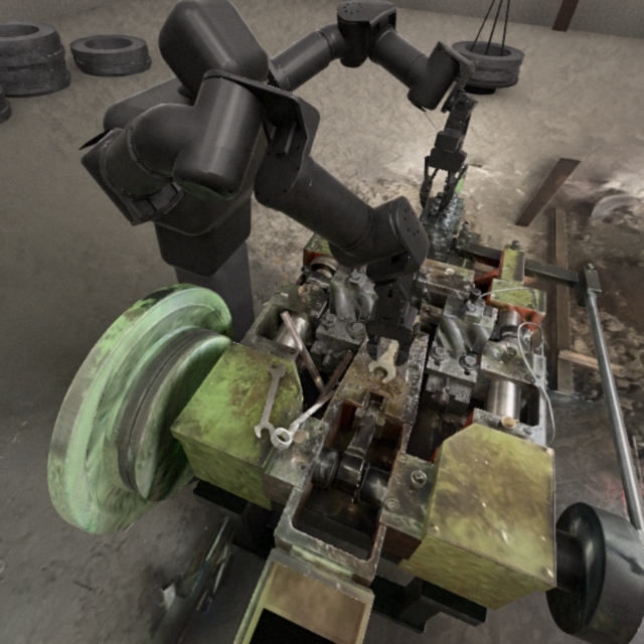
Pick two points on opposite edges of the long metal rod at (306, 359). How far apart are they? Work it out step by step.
Actual size ~ 19.9 cm
Edge pixels: (283, 312), (322, 390)
Apparent size = sqrt((322 - 283)**2 + (390 - 312)**2) = 87 px
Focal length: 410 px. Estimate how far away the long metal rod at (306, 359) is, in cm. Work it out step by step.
Distance from the camera = focal length * actual size / apparent size = 410 * 19.9 / 87 = 93.8 cm
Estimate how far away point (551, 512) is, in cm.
65.8
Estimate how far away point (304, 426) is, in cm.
78.3
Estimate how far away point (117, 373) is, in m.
0.677
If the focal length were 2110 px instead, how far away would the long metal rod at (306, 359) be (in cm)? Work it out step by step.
Distance from the camera = focal length * actual size / apparent size = 2110 * 19.9 / 87 = 482.6 cm
